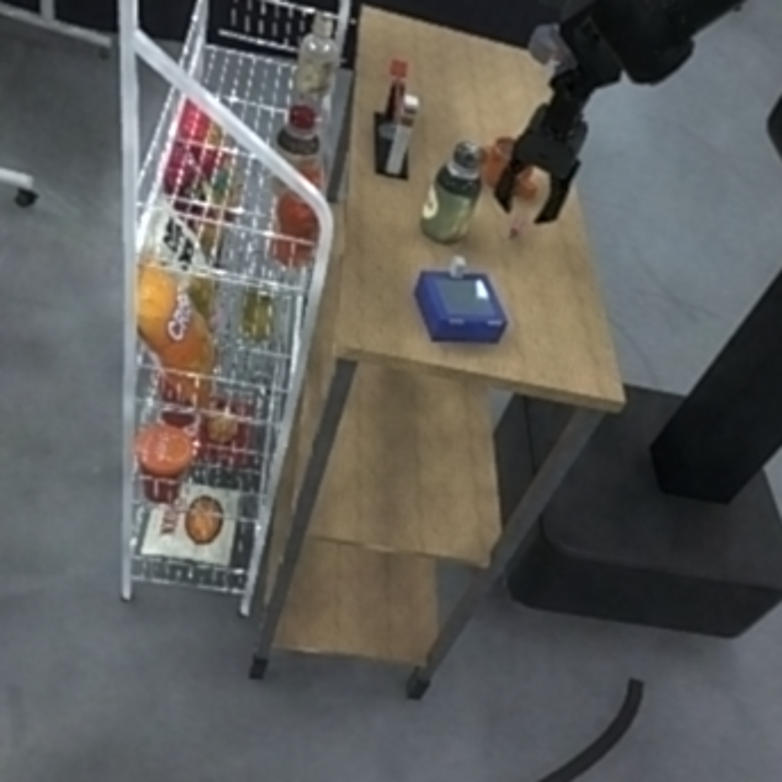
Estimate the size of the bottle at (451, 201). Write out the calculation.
Physical size: about 10.5 cm
Endpoints: (438, 243), (463, 168)
Size in pixels = sqrt((463 - 438)^2 + (243 - 168)^2) = 79 px
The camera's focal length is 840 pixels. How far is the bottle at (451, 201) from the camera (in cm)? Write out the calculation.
Distance = focal length * physical size / size in pixels = 840 * 10.5 / 79 = 111.6 cm
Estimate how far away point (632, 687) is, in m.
1.908
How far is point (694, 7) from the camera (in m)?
0.880
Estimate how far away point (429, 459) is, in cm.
150.1
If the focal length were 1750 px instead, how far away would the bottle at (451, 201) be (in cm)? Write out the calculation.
Distance = focal length * physical size / size in pixels = 1750 * 10.5 / 79 = 232.6 cm
